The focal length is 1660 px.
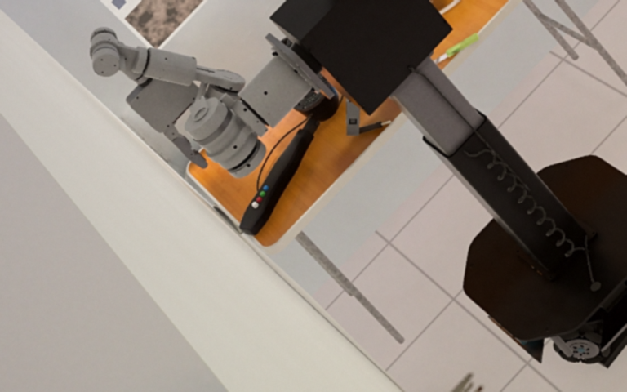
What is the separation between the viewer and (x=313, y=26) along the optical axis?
3.705 meters

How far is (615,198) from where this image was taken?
4.379 metres

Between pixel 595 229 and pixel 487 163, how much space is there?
0.436m

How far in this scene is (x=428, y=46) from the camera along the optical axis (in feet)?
12.669

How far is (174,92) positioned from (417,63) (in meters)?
0.684

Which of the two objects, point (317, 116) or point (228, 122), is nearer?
point (228, 122)

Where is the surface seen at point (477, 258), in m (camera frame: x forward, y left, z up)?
(4.558, -0.449, -0.171)

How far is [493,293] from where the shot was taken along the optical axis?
4.441 meters

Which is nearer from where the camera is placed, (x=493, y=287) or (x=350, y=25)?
(x=350, y=25)

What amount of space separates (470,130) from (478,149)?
0.054 metres

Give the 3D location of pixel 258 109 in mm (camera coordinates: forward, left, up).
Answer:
(3768, 125, 195)

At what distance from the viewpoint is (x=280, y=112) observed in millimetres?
3790

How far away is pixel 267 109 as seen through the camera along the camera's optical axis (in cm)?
377.2

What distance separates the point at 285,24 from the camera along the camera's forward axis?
3777mm

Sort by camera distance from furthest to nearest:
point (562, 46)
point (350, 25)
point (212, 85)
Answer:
point (562, 46) → point (212, 85) → point (350, 25)

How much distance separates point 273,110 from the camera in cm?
377.8

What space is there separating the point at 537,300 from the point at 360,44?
956mm

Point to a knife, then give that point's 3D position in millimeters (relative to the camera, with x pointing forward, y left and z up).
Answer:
(476,37), at (4383, -429, 416)
